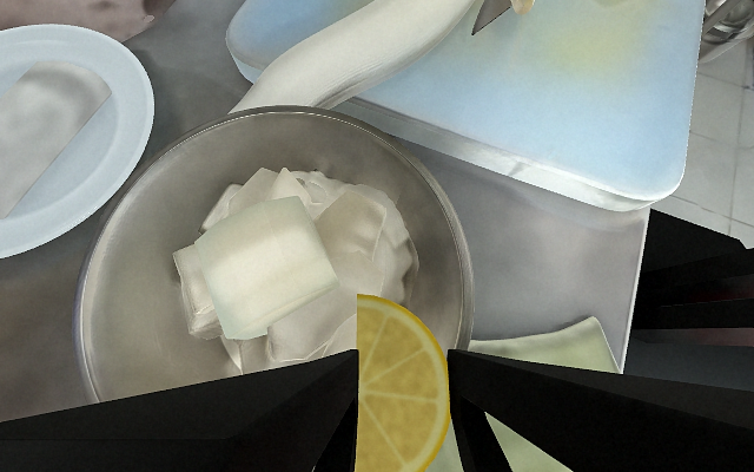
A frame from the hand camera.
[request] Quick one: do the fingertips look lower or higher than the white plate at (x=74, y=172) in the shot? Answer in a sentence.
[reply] In the shot, the fingertips appear lower than the white plate at (x=74, y=172).
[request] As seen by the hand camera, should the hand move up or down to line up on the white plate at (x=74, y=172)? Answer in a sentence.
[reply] I'd say up.
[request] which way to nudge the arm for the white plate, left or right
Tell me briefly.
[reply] Left.
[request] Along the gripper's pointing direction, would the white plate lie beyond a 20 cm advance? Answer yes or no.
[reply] No.
